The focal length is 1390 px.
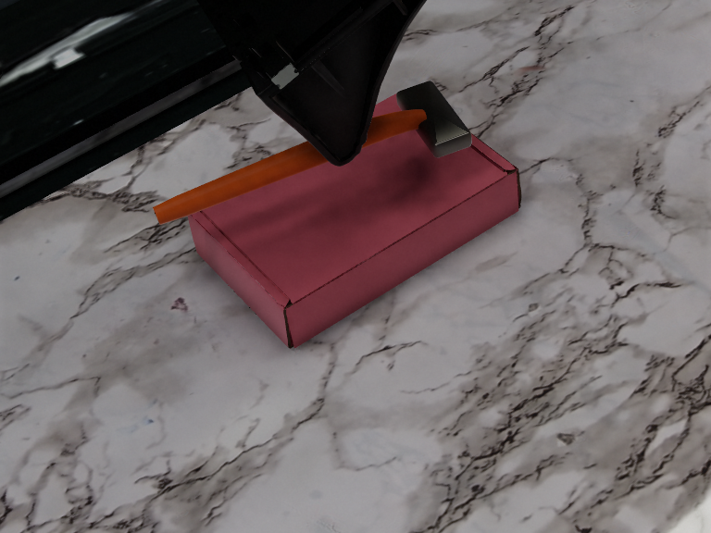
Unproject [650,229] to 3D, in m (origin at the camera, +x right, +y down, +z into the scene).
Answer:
(0.130, -0.016, 0.614)

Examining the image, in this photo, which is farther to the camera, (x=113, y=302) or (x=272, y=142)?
(x=272, y=142)

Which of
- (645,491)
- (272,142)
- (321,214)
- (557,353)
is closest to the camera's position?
(645,491)

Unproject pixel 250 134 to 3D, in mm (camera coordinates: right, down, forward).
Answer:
(-52, -66, 693)

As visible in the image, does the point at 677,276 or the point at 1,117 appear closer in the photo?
the point at 677,276

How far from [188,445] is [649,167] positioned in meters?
0.25

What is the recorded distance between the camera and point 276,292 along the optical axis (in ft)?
1.90

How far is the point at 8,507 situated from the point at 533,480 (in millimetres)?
207

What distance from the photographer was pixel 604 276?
598mm

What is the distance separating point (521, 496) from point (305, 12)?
197 millimetres

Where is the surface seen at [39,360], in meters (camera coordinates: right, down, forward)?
(-0.137, 0.041, 0.604)

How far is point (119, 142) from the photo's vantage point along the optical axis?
728 millimetres

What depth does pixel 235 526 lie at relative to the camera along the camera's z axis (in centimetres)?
53.2

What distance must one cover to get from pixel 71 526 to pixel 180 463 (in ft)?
0.16

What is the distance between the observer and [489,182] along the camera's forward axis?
0.61 m

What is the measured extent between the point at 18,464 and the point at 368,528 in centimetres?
15.0

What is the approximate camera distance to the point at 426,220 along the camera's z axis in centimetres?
59.9

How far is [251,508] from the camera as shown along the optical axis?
537 millimetres

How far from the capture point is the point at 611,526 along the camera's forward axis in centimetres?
51.2

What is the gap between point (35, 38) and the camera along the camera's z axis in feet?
2.52

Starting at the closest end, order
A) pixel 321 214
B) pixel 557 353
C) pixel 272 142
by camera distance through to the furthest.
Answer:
pixel 557 353, pixel 321 214, pixel 272 142

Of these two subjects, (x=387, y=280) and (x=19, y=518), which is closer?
(x=19, y=518)

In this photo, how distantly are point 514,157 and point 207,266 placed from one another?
15.4cm
